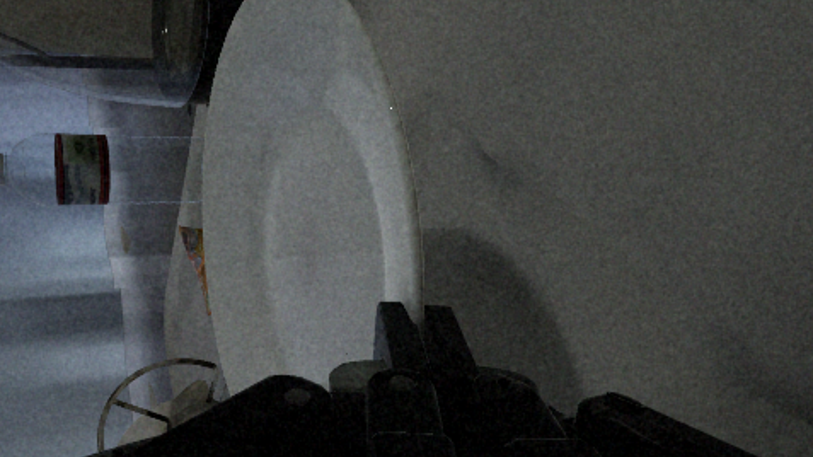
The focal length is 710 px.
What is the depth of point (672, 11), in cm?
19.8
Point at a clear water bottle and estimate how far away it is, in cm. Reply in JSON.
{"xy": [176, 164], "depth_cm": 64.3}
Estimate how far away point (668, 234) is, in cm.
20.2
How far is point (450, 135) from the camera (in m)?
0.299
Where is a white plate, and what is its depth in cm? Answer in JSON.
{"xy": [282, 125], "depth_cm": 25.0}
